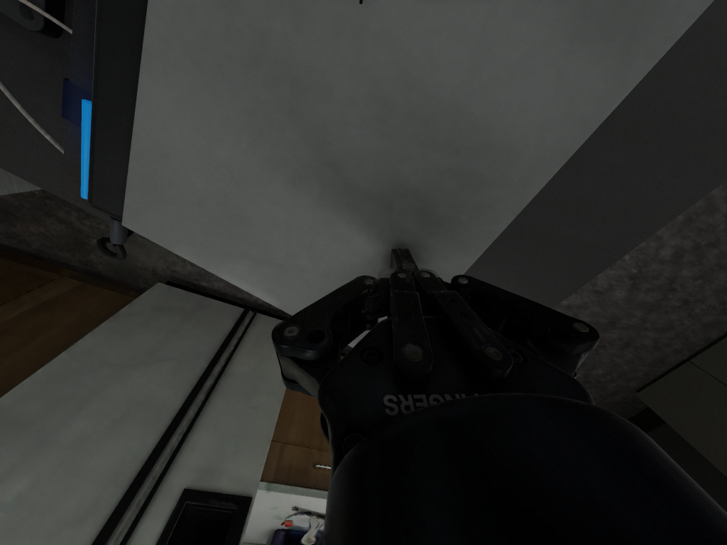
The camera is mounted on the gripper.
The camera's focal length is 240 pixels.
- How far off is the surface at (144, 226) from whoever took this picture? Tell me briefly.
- About 18.1 cm from the camera.
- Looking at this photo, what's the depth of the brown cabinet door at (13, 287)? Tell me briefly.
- I'd say 112.7 cm.
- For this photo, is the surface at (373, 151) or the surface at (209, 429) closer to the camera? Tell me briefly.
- The surface at (373, 151) is nearer the lens.
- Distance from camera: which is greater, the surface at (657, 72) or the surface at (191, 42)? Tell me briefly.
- The surface at (657, 72) is further away.
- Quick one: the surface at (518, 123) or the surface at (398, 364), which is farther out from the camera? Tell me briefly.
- The surface at (518, 123) lies farther out.
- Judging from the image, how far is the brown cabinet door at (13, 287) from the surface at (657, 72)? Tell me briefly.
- 217.7 cm
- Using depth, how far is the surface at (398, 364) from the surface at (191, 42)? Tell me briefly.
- It comes to 19.6 cm.
